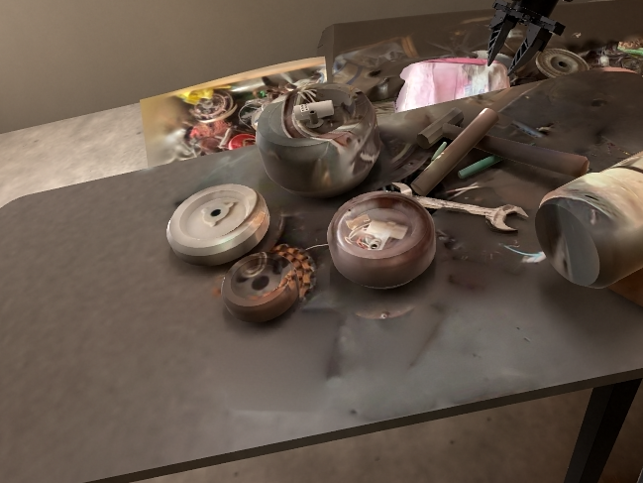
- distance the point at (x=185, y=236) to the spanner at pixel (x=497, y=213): 51.0 cm
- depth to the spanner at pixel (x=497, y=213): 82.5 cm
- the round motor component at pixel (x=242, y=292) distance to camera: 78.0 cm
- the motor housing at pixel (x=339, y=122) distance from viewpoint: 92.8 cm
